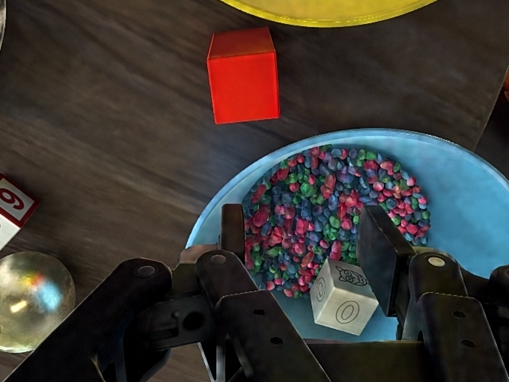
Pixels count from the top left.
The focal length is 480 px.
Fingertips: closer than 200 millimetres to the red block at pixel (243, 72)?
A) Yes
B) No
A) Yes

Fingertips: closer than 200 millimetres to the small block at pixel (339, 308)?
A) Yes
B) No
A) Yes

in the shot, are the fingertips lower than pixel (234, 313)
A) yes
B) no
B) no

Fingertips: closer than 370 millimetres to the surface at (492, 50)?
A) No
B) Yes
B) Yes

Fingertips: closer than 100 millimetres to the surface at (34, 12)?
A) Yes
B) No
B) No

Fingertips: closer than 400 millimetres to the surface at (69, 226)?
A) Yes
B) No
A) Yes

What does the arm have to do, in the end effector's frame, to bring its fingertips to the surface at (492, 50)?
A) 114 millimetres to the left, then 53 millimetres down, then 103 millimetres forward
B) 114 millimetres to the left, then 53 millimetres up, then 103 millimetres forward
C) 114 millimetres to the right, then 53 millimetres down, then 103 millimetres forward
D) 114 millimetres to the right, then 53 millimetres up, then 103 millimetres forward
D) 114 millimetres to the right, then 53 millimetres up, then 103 millimetres forward

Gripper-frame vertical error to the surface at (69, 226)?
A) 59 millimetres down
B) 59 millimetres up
A) 59 millimetres down

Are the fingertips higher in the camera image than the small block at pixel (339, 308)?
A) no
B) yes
B) yes

